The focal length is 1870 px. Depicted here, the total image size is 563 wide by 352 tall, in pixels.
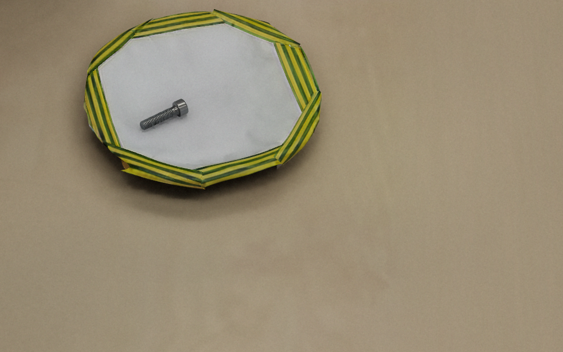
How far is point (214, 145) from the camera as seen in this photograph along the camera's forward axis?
1.14 meters

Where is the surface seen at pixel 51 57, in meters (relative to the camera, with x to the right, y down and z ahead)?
(-0.147, -0.076, 1.195)

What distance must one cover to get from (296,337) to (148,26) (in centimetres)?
24.2

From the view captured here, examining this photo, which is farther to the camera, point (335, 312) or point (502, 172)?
point (502, 172)

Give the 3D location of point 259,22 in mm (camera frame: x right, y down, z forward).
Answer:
(-14, -98, 1184)

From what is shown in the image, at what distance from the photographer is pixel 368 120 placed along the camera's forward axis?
3.824 ft

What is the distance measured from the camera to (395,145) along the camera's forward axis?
115.1cm

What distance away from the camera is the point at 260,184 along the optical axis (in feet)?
3.70

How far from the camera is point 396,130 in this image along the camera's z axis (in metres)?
1.16

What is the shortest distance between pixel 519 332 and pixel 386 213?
11.3 centimetres

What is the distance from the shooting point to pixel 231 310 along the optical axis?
3.488 feet

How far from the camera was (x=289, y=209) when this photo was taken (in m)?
1.11

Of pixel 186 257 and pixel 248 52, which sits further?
pixel 248 52

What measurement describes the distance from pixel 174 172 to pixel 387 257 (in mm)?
135

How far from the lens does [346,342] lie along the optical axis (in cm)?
105.0

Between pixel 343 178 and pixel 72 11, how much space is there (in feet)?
0.74
